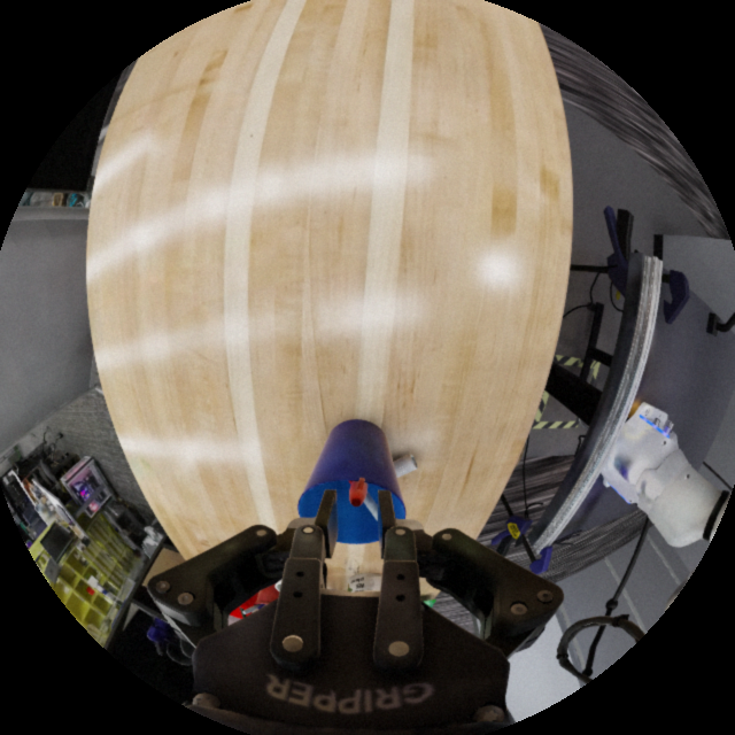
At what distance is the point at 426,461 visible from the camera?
0.275 m

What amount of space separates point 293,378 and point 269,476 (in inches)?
5.39

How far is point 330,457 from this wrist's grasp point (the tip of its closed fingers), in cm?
6.2

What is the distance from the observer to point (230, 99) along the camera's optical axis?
0.469 ft

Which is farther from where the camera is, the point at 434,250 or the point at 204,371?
the point at 204,371

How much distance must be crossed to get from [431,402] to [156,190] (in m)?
0.371

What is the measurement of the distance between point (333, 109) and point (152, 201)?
0.685 feet

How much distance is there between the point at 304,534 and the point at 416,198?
0.240 metres

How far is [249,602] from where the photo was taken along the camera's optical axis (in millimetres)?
344

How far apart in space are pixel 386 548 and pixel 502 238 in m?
0.243

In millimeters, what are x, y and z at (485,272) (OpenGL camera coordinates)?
(104, 83, -208)

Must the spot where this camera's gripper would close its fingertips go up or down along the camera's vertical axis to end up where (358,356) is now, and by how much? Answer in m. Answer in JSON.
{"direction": "up", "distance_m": 0.088}

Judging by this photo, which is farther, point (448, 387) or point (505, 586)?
point (448, 387)

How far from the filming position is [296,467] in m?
0.281

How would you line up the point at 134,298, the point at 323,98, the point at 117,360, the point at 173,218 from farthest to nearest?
the point at 117,360 > the point at 134,298 > the point at 173,218 > the point at 323,98

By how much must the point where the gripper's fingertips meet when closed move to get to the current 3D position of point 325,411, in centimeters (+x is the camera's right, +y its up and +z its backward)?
(-3.6, 3.5, -11.6)

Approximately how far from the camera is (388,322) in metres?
0.225

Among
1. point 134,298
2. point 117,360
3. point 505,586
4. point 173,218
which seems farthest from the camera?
point 117,360

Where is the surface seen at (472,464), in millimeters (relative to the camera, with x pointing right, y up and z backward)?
(122, -113, -278)

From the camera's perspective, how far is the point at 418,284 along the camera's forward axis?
213 mm

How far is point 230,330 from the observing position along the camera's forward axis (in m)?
0.228

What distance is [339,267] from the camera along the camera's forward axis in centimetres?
20.9

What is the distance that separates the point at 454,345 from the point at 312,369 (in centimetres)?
13.1

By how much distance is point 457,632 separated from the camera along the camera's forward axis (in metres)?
0.043

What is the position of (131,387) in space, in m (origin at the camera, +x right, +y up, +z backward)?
(-0.311, -0.026, -0.252)

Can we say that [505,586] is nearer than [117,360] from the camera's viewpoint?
Yes

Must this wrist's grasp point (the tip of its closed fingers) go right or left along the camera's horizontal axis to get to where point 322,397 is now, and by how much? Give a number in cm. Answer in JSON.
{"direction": "left", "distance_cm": 3.8}
